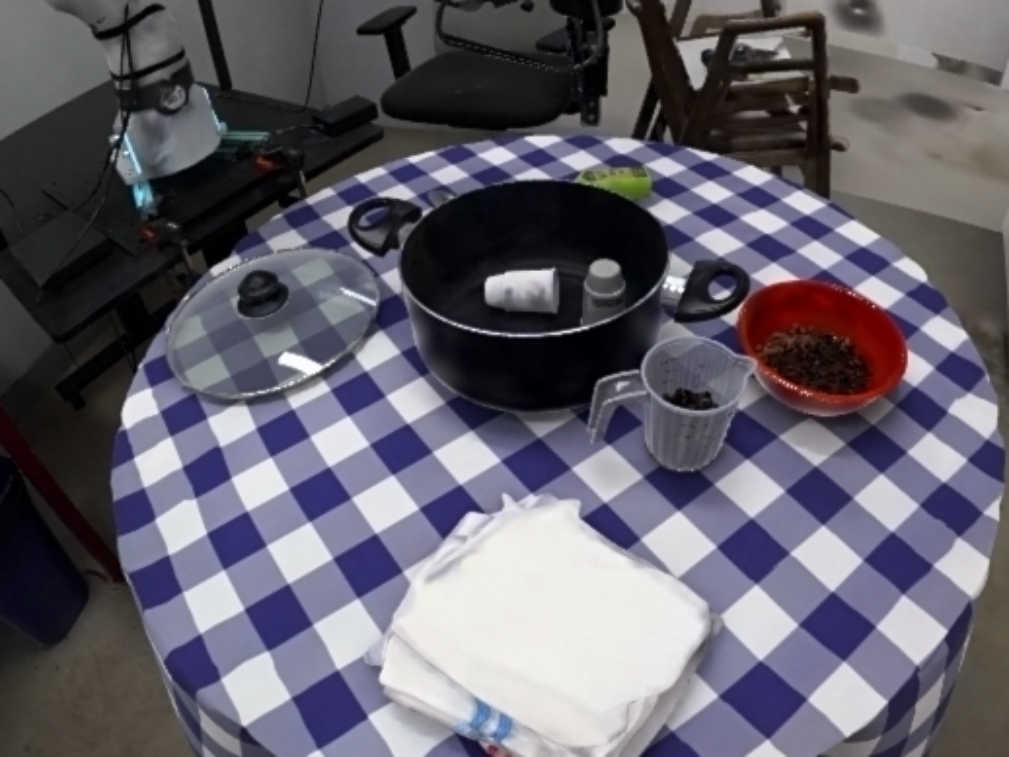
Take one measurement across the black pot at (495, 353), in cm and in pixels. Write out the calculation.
Actual size ~ 28.6 cm
Edge pixels: (409, 312), (743, 269)
Size in pixels = sqrt((743 - 409)**2 + (312 - 269)**2) = 337 px
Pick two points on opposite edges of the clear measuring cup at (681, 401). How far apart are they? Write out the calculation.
Actual size ~ 10.2 cm
Edge pixels: (607, 376), (732, 419)
Size in pixels = sqrt((732 - 607)**2 + (419 - 376)**2) = 132 px
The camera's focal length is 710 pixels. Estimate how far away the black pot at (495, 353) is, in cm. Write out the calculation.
Distance from the camera = focal length * actual size / size in pixels = 710 * 28.6 / 337 = 60.3 cm
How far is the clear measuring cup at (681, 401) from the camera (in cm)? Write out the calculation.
Distance from the camera = focal length * actual size / size in pixels = 710 * 10.2 / 132 = 54.9 cm
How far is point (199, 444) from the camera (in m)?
0.621
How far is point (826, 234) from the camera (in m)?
0.818
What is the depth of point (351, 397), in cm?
65.6
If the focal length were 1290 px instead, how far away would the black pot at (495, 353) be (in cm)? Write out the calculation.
Distance from the camera = focal length * actual size / size in pixels = 1290 * 28.6 / 337 = 109.5 cm
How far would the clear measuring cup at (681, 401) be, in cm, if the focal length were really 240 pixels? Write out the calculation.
Distance from the camera = focal length * actual size / size in pixels = 240 * 10.2 / 132 = 18.5 cm
